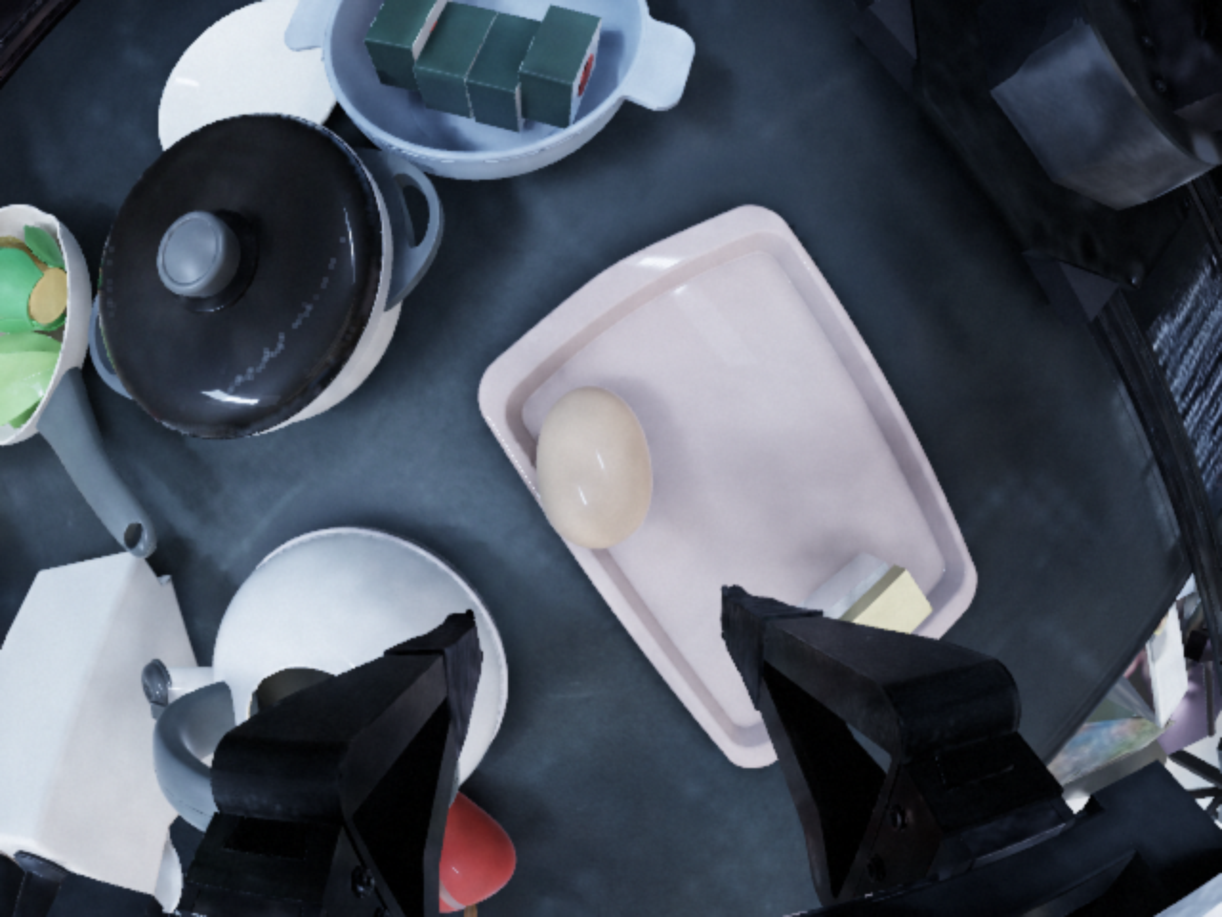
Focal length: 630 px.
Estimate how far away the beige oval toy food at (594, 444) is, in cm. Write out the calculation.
Actual size ≈ 5.7 cm
Endpoints: (594, 385), (594, 548)
Size in the image = 548 - 385 = 163 px
Depth = focal length × actual size / size in the image = 630 × 5.7 / 163 = 22.0 cm
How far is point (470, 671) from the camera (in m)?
0.132
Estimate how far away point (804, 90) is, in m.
0.253
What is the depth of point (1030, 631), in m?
0.285
